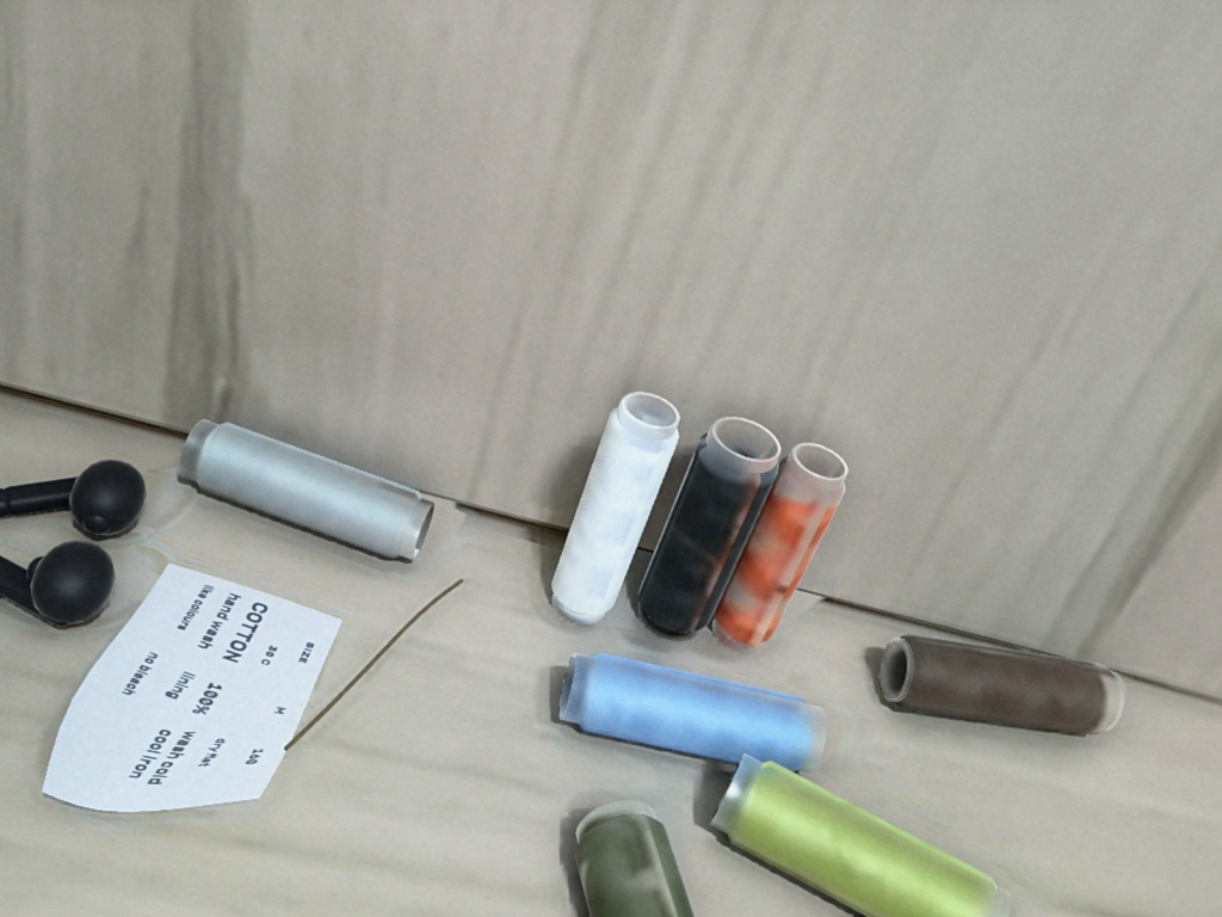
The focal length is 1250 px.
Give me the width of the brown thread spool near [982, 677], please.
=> around 0.018m
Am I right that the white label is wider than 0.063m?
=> no
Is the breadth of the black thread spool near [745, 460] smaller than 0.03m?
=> yes
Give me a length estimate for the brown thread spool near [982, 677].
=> around 0.063m
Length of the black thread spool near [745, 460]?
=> around 0.061m
